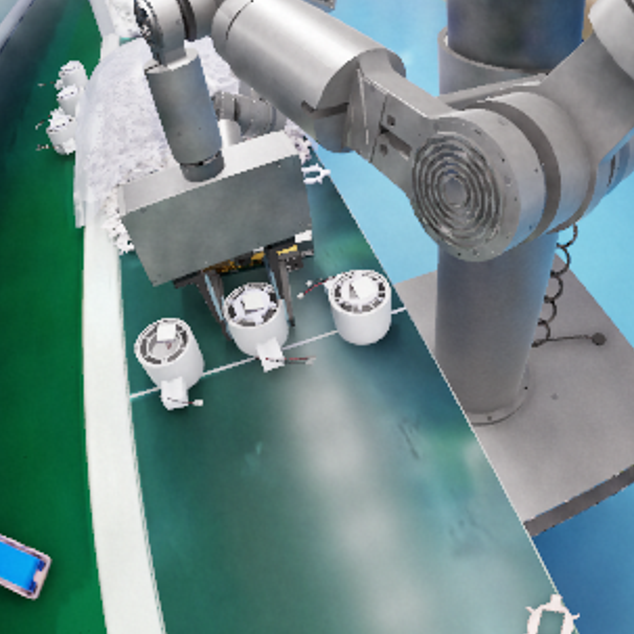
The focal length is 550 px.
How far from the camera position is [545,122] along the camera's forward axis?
21.3cm

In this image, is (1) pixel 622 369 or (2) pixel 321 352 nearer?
(2) pixel 321 352

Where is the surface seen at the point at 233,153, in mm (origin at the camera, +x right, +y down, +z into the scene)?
(-69, -135, 438)

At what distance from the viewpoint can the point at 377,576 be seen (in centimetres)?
42.0

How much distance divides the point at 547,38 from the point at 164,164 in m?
0.577

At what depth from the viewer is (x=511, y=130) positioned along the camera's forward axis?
0.206 m

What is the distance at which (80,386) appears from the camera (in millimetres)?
596

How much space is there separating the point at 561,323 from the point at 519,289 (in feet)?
1.322

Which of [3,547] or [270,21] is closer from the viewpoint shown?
[270,21]

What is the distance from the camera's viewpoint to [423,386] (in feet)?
1.746

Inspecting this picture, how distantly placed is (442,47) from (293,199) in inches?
8.48

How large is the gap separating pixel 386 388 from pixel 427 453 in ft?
0.267

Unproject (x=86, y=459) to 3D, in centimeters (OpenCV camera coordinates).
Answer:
(-24.1, 15.2, 53.3)

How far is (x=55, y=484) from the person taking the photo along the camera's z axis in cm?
51.6

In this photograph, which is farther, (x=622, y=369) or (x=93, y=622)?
(x=622, y=369)

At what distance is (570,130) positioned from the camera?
0.218m

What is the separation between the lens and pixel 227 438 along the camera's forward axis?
1.720ft
